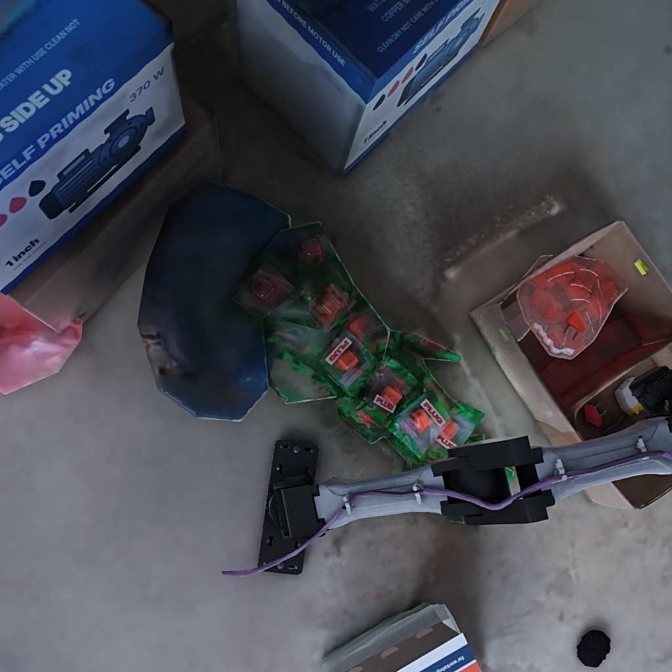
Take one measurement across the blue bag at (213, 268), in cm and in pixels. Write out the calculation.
True span ≈ 34.5 cm
Opposite edges: (194, 417), (225, 185)
Span in the image = √((225 - 194)² + (417 - 185)²) = 234 px
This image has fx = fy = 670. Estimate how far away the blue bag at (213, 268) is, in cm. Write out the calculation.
Depth = focal length · true span / span in the image = 670 · 34.5 / 234 = 98.8 cm
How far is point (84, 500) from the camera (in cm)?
102.0
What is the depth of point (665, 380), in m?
0.93
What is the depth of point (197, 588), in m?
1.02
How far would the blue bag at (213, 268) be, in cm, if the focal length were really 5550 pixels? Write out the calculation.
Depth = focal length · true span / span in the image = 5550 · 34.5 / 234 = 818.3 cm
